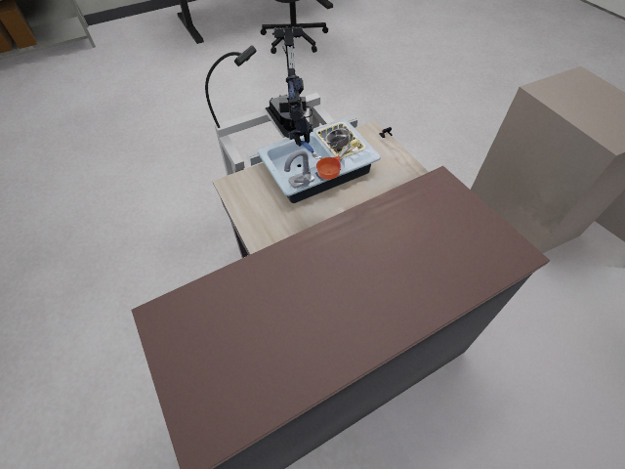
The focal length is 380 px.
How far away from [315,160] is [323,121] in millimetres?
315

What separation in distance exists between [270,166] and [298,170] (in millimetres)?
119

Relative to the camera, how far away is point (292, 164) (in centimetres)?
150.4

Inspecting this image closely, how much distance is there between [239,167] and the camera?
1.589 metres

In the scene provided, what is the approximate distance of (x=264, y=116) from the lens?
1.683 metres

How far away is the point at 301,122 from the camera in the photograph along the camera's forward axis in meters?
1.383

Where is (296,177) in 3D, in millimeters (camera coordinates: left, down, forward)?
(58, -209, 1370)

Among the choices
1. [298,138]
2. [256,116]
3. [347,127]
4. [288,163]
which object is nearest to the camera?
[288,163]

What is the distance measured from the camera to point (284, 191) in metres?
1.343

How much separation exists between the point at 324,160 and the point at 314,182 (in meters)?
0.098

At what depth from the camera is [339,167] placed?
1389 millimetres

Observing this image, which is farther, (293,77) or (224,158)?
(224,158)

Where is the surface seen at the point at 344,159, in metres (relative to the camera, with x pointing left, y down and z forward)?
(-0.116, -0.277, 1.399)

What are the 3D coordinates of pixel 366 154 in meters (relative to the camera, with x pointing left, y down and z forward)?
(-0.202, -0.300, 1.424)

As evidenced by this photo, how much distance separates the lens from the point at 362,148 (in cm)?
145.7

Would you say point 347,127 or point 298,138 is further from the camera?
point 347,127

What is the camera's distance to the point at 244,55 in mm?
1293

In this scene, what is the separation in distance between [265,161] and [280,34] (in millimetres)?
452

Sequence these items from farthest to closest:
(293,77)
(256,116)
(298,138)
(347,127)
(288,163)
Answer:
1. (256,116)
2. (347,127)
3. (298,138)
4. (293,77)
5. (288,163)

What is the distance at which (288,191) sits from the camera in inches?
52.90

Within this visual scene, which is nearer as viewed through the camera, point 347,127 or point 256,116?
point 347,127

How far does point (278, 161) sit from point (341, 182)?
0.267 m

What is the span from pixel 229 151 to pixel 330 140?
426 millimetres
